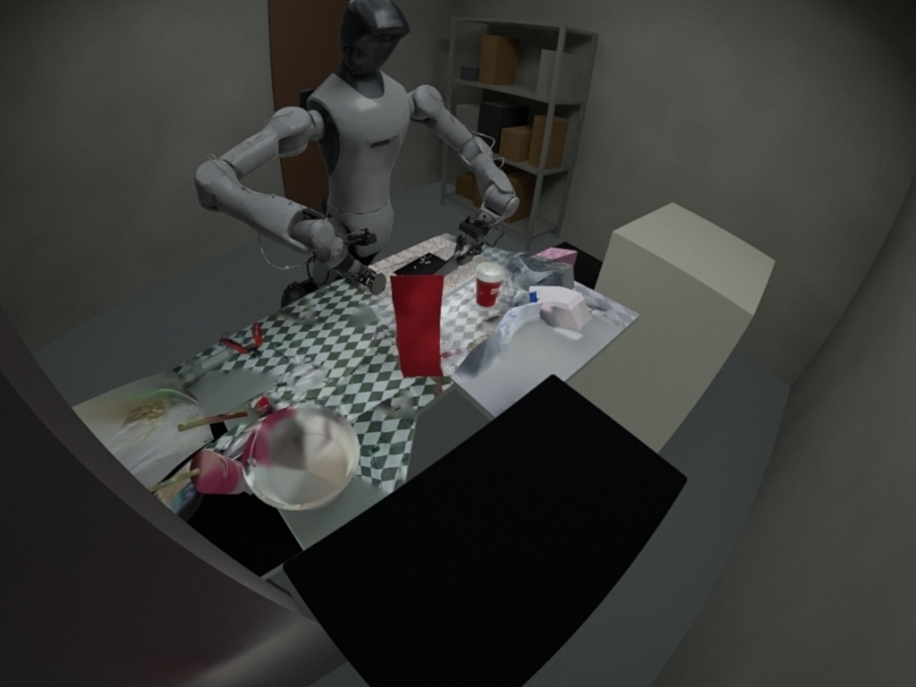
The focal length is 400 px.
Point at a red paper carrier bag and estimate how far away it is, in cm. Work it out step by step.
Pixel: (413, 317)
Edges: (396, 326), (439, 325)
Span in the image = sqrt((439 - 396)^2 + (326 - 325)^2) = 43 px
Real span: about 10.2 cm
Distance = focal length * real span / span in the image = 400 * 10.2 / 43 = 94.9 cm
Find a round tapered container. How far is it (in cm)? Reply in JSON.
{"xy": [289, 464], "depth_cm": 74.6}
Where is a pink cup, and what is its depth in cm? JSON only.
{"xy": [209, 463], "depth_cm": 62.5}
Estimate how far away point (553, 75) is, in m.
2.052
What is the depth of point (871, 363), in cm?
97.0
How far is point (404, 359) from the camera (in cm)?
95.7
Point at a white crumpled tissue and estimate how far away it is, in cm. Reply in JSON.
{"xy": [307, 373], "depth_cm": 95.0}
